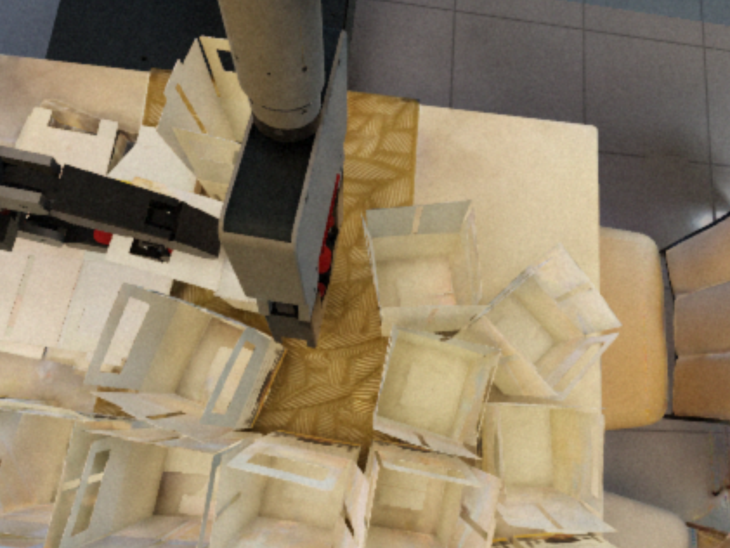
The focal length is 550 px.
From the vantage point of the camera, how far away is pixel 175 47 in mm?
1166

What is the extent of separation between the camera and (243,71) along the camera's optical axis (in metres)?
0.314

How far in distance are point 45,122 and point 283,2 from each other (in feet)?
1.947

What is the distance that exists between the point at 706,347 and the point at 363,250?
0.602 meters

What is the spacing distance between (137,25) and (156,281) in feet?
2.287

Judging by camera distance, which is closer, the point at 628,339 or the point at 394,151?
the point at 394,151

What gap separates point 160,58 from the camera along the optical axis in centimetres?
116.1

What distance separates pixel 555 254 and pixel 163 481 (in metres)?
0.512

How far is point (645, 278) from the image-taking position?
0.975 meters

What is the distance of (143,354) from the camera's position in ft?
1.925

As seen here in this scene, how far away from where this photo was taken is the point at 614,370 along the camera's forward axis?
93.5 centimetres

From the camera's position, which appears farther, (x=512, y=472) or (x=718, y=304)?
(x=718, y=304)

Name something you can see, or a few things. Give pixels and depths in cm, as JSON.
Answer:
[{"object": "white box", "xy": [443, 293], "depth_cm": 72.5}]

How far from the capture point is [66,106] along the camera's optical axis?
0.786 meters

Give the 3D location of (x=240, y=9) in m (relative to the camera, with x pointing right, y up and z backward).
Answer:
(-0.053, 0.119, -0.273)

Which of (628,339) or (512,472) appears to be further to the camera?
(628,339)

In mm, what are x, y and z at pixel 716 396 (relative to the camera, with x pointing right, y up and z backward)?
(563, -196, -792)

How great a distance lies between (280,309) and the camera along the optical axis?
1.570 ft
